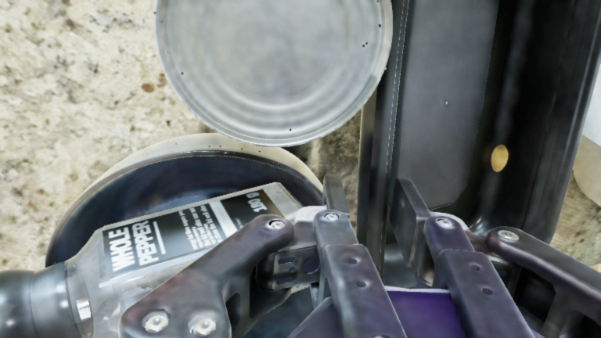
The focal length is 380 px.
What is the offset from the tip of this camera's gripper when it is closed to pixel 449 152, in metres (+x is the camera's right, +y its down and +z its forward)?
(0.063, -0.023, 0.064)

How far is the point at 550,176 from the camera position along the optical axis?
0.786ft

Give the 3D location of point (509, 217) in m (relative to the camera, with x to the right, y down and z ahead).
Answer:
(0.143, 0.033, 0.262)

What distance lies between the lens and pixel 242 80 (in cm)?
13.0

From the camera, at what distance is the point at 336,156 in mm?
273

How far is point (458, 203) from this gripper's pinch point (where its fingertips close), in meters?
0.119

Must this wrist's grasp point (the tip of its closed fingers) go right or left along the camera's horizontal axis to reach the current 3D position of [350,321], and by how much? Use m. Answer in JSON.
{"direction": "left", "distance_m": 0.019}

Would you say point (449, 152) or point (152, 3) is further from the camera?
point (449, 152)

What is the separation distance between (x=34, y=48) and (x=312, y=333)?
229 millimetres

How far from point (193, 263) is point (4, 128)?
0.215 meters

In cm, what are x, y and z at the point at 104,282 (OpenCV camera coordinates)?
(-9.2, 5.3, 18.0)

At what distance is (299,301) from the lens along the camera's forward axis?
295mm

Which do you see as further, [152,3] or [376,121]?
[152,3]

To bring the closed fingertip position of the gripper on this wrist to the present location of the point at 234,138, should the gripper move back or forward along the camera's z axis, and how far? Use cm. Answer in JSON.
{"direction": "back", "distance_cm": 3.7}

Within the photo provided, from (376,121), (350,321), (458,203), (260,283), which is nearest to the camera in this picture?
(350,321)

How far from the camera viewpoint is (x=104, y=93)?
23.4 centimetres

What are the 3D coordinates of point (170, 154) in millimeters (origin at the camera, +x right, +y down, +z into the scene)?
(-63, -7, 185)

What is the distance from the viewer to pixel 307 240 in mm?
122

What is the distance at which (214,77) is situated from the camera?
0.127 meters

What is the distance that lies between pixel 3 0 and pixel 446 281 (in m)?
0.252

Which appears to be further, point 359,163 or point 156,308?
point 359,163

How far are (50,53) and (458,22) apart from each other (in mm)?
230

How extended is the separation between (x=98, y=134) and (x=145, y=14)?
8.4 centimetres

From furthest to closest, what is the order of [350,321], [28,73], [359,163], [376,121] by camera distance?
[28,73]
[359,163]
[376,121]
[350,321]

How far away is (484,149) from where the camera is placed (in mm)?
256

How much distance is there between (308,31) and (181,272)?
0.270ft

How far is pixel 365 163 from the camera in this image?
19.6cm
